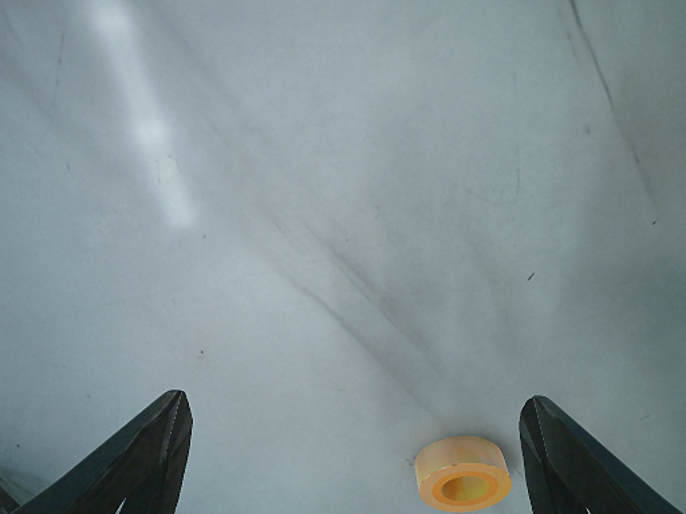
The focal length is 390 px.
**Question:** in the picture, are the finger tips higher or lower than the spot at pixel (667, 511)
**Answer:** higher

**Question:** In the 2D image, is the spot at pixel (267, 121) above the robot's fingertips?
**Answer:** yep

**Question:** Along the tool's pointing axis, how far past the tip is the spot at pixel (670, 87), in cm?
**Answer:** roughly 7.1 centimetres

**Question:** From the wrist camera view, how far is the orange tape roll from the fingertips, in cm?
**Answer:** roughly 13.8 centimetres

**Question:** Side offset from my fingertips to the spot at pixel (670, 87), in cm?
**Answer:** right by 9.8 centimetres

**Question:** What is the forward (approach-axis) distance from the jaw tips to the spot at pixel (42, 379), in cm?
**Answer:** roughly 6.5 centimetres

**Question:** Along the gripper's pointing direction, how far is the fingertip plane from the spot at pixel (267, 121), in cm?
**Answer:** roughly 6.8 centimetres

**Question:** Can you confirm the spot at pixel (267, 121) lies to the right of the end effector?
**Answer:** nope

